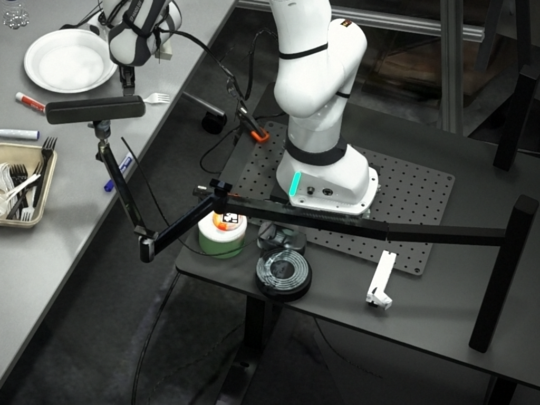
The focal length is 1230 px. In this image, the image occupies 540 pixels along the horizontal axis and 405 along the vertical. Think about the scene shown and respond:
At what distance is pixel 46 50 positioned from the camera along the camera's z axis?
3001mm

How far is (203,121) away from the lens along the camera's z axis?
3827 mm

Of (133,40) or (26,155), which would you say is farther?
(26,155)

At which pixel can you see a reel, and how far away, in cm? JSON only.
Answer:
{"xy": [288, 276], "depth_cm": 257.6}

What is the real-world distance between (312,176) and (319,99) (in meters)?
0.273

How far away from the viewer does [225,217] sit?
261.1 cm

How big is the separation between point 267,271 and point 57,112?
64.0 centimetres

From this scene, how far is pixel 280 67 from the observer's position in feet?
7.895

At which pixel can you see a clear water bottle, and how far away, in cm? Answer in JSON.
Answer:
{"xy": [15, 10], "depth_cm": 300.2}

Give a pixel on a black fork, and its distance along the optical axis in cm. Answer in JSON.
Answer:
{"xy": [46, 155], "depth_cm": 273.3}

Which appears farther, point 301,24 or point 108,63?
point 108,63

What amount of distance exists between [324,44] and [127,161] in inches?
24.66

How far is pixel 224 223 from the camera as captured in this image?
2600mm

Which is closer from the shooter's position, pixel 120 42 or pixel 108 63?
pixel 120 42

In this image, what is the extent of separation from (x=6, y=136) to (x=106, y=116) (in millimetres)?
717

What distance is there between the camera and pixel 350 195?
8.676 ft

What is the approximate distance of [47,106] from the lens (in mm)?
2165

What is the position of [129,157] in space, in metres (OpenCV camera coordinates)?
(-0.318, -0.101, 2.784)

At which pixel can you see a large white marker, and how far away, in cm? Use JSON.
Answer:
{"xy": [22, 135], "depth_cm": 281.4}

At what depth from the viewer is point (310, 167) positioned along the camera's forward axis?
261.3cm

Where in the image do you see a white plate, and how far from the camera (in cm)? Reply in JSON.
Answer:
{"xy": [49, 60], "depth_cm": 298.7}

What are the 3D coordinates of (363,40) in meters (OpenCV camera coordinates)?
(0.190, -0.329, 2.491)

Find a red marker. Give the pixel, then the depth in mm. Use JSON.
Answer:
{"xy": [27, 100], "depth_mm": 2882}
